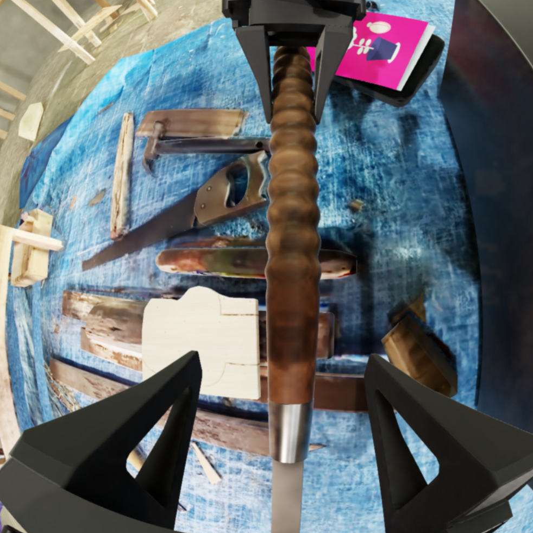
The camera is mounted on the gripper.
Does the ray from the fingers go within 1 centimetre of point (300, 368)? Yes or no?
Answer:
No.
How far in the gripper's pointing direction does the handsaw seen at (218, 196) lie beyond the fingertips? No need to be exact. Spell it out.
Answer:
Thirty-five centimetres.
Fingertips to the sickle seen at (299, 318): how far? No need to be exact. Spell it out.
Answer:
Four centimetres.
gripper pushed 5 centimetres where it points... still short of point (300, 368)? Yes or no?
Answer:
No.
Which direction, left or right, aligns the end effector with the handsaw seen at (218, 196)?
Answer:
Left.
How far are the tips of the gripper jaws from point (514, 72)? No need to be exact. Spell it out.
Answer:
Twenty-eight centimetres.
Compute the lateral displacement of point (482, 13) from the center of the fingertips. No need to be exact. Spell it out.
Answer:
Right nineteen centimetres.
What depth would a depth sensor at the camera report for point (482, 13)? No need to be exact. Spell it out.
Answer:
Fourteen centimetres.
